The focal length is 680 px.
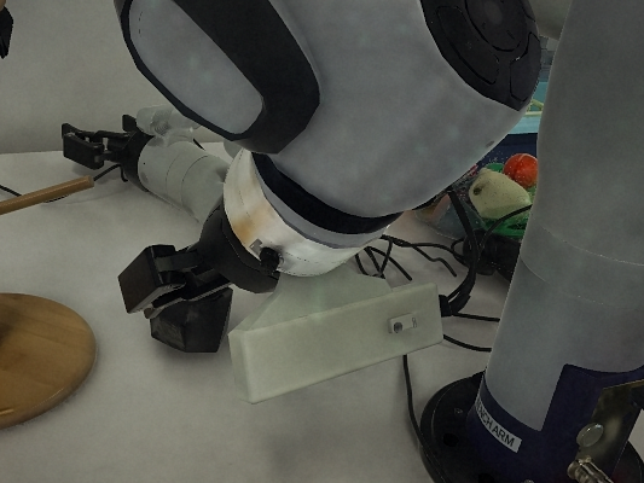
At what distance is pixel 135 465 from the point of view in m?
0.445

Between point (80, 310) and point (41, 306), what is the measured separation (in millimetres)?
35

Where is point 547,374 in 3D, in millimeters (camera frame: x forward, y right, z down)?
(415, 137, 81)

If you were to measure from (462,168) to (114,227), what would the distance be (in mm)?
536

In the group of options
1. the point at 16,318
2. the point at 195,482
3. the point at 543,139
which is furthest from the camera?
the point at 16,318

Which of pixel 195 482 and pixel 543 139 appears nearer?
pixel 543 139

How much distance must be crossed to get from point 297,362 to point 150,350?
233mm

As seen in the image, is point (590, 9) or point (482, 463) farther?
point (482, 463)

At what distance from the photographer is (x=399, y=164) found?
0.903 feet

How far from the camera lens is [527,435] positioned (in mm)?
437

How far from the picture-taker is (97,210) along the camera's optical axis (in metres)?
0.766

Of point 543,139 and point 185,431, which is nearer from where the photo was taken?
point 543,139

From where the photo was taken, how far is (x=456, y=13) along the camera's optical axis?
0.785 feet

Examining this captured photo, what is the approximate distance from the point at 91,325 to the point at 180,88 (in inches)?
13.59

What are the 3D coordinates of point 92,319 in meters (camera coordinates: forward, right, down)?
(0.582, -0.199, 0.067)

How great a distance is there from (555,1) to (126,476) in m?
0.407

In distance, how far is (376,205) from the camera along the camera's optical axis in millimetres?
304

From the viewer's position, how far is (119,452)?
0.454m

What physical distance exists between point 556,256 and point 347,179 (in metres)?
0.161

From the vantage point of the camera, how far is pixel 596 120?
0.347m

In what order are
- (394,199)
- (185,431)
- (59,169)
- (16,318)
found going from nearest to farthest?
1. (394,199)
2. (185,431)
3. (16,318)
4. (59,169)

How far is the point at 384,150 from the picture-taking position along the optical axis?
0.889ft

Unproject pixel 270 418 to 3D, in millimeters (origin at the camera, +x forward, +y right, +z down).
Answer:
(502, -39, 131)
